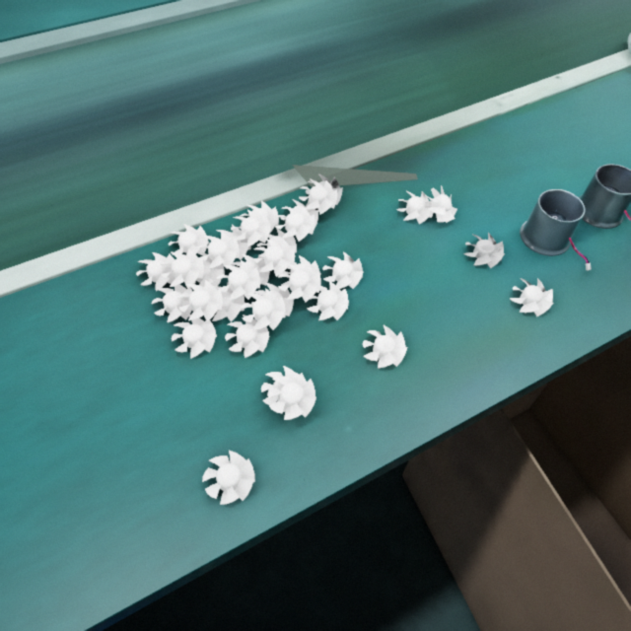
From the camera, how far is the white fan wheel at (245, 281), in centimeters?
61.7
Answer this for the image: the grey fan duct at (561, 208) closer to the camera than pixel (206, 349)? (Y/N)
N
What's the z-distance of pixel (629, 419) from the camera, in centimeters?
109.9
